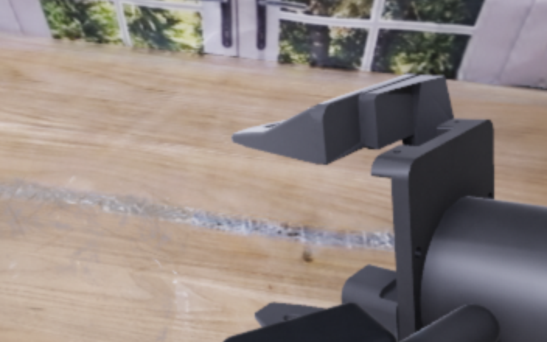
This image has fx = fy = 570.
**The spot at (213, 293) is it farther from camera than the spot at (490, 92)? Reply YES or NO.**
NO.

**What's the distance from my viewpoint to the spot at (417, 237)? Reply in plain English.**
From where the picture was taken, the spot at (417, 237) is about 18.7 cm away.

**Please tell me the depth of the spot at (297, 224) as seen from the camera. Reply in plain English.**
Looking through the camera, the spot at (297, 224) is about 63.6 cm away.

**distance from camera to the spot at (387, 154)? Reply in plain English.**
In camera coordinates, the spot at (387, 154) has a depth of 18.8 cm.

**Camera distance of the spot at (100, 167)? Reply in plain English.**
Looking through the camera, the spot at (100, 167) is about 67.7 cm away.

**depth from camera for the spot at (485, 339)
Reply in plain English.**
Along the camera's viewing axis, the spot at (485, 339) is 17.2 cm out.

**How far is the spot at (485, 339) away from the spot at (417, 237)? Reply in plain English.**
The estimated distance from the spot at (417, 237) to the spot at (485, 339) is 3.5 cm.

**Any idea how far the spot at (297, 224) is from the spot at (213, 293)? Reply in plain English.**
The real-world distance between the spot at (297, 224) and the spot at (213, 293) is approximately 12.2 cm.

